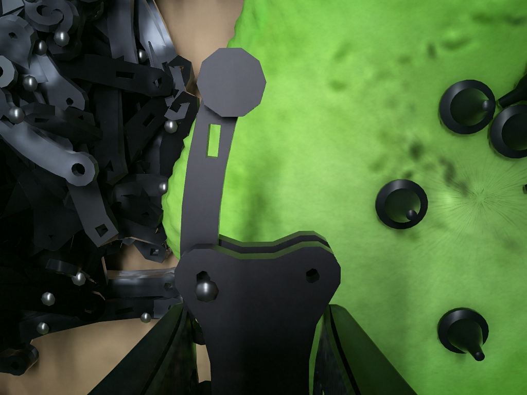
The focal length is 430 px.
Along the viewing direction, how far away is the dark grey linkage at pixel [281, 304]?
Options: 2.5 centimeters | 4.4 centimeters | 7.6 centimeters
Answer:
7.6 centimeters
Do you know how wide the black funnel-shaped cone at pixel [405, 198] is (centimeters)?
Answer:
1.6 centimeters.
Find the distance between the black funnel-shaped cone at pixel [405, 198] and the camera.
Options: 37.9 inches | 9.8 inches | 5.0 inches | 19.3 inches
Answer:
5.0 inches
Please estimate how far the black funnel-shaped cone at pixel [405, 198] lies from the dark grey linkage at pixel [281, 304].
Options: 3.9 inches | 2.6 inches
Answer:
2.6 inches
